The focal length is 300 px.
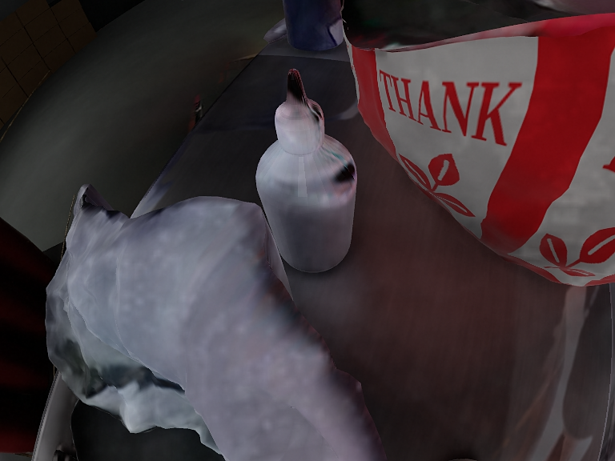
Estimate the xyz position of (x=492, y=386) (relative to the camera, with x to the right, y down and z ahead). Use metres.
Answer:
(0.111, 0.094, 0.139)

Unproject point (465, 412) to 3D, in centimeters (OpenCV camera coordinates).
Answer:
(9.1, 10.5, 13.4)

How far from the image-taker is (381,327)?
0.17 m

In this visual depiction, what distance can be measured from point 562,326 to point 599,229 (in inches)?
4.93

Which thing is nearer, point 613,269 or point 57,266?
point 613,269

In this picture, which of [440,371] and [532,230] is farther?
[440,371]

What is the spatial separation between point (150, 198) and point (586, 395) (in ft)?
1.22

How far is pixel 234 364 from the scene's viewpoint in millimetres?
64

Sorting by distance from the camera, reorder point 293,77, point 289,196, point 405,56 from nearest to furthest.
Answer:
point 405,56 → point 293,77 → point 289,196

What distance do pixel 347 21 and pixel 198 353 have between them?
0.14 m

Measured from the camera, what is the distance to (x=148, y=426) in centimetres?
12.0

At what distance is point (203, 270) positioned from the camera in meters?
0.09

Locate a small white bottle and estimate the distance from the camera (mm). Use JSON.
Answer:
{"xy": [321, 197], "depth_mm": 122}

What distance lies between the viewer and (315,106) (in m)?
0.10

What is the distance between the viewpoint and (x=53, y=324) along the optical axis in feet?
0.46

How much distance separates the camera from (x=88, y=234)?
117 millimetres

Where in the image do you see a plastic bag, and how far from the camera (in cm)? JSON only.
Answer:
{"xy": [207, 342], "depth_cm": 6.9}

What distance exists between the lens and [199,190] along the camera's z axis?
0.750 ft

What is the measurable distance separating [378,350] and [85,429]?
197mm
